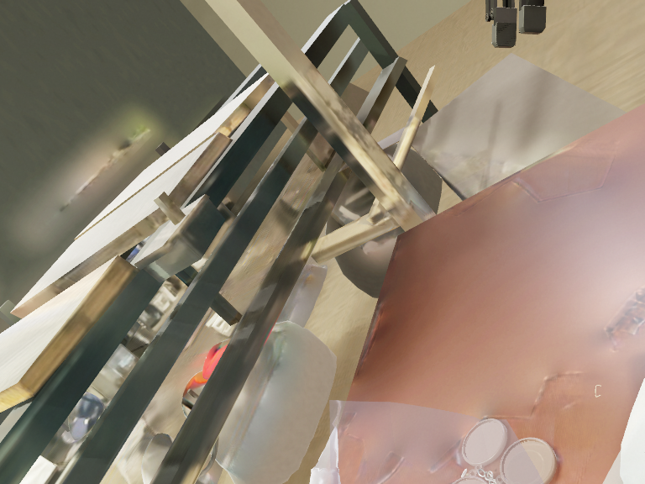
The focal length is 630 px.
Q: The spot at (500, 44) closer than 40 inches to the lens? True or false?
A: True.
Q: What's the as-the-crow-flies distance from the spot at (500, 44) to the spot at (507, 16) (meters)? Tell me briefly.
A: Measured point to point, the spot at (500, 44) and the spot at (507, 16) are 0.023 meters apart.
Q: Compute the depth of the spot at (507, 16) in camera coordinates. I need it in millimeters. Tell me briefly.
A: The spot at (507, 16) has a depth from the camera of 513 millimeters.
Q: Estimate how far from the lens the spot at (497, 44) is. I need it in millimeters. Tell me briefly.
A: The spot at (497, 44) lies at roughly 513 millimeters from the camera.
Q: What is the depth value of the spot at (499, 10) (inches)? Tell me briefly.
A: The spot at (499, 10) sits 20.1 inches from the camera.
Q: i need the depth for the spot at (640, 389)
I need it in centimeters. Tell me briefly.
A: The spot at (640, 389) lies at roughly 43.6 centimeters from the camera.
